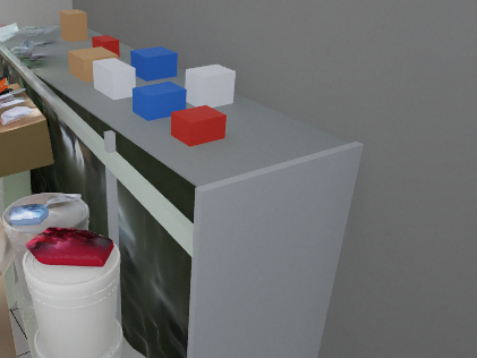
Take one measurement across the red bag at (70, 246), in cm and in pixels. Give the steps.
Physical size: about 29.4 cm
Edge pixels: (26, 244), (112, 249)
Size in the image = sqrt((112 - 26)^2 + (249 - 244)^2) = 86 px
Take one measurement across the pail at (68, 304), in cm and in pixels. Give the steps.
Physical size: about 27.6 cm
Edge pixels: (34, 308), (116, 300)
Size in the image = sqrt((116 - 34)^2 + (308 - 300)^2) = 82 px
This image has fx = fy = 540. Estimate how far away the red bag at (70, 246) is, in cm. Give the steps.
Distance from the camera = focal length * physical size / size in the image = 540 * 29.4 / 86 = 184.6 cm
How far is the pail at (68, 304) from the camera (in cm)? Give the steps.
Distance from the camera = focal length * physical size / size in the image = 540 * 27.6 / 82 = 181.8 cm
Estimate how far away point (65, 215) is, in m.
2.098
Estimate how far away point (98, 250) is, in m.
1.791
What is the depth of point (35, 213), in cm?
204.0
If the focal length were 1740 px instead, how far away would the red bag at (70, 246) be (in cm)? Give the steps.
Distance from the camera = focal length * physical size / size in the image = 1740 * 29.4 / 86 = 594.8 cm
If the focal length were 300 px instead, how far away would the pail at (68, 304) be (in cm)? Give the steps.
Distance from the camera = focal length * physical size / size in the image = 300 * 27.6 / 82 = 101.0 cm
